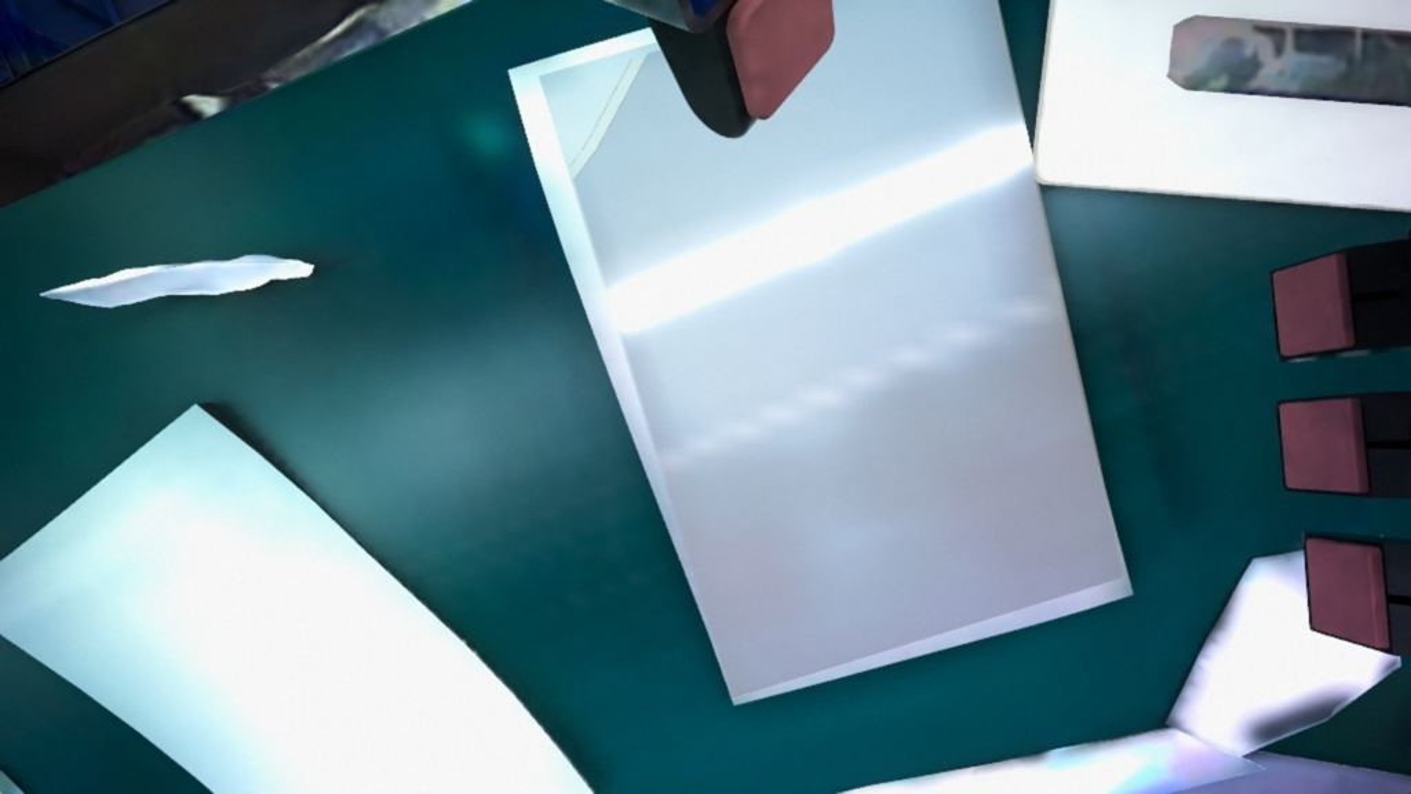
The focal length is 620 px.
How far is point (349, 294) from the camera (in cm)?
24.6
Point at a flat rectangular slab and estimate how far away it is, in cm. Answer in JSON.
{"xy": [868, 502], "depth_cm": 23.0}
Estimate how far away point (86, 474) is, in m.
0.252
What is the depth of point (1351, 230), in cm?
24.1
